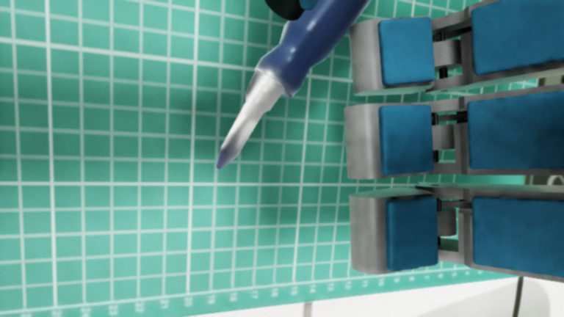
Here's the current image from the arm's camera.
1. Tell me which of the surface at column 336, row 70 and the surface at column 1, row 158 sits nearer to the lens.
the surface at column 1, row 158
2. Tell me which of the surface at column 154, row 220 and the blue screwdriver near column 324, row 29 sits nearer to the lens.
the blue screwdriver near column 324, row 29
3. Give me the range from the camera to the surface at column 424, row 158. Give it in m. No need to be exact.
0.10 m
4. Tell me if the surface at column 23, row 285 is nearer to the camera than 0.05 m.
nope
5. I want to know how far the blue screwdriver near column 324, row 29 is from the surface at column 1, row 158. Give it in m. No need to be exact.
0.12 m
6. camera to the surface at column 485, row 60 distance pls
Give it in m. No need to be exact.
0.10 m
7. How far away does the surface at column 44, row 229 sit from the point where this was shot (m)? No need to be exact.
0.12 m
